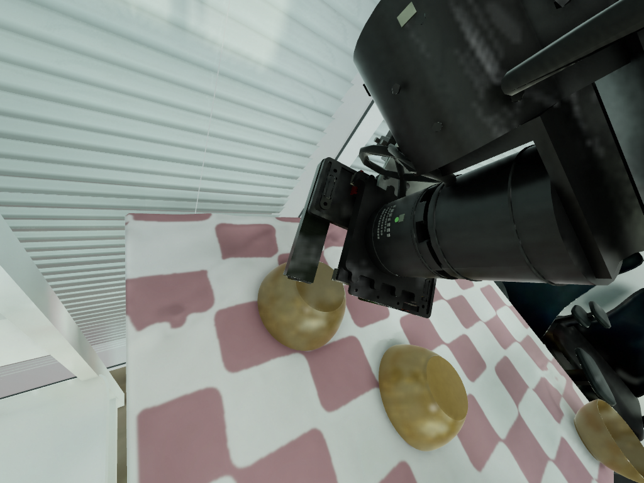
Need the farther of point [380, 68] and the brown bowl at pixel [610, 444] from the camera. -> The brown bowl at pixel [610, 444] sits farther back.
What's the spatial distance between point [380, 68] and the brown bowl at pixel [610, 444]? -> My estimate is 27.3 inches.
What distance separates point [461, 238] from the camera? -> Roughly 3.9 inches from the viewpoint.
